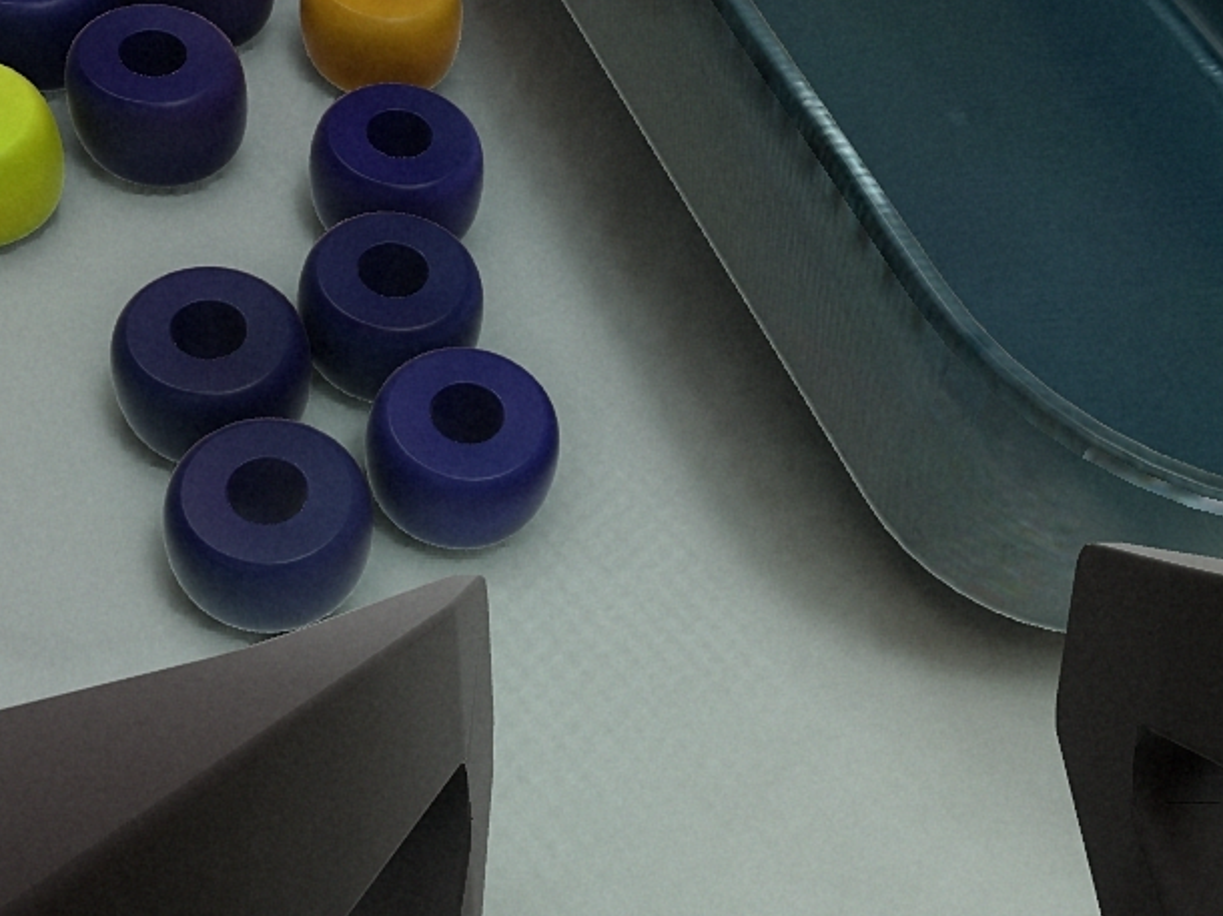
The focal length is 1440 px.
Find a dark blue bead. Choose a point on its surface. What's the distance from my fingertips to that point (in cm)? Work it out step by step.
Where the fingertips would meet: pixel (775, 650), depth ≈ 9.9 cm
Dark blue bead: pixel (149, 95), depth ≈ 22.8 cm
Forward = object depth - fingertip depth = 22.8 - 9.9 = 12.9 cm
Right of the fingertips ≈ -8.6 cm
Down from the fingertips ≈ -7.7 cm
Distance = √(forward² + right² + down²) = √(12.9² + (-8.6)² + (-7.7)²) = 17.3 cm
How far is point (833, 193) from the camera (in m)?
0.191
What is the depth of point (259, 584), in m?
0.190
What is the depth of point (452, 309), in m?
0.217
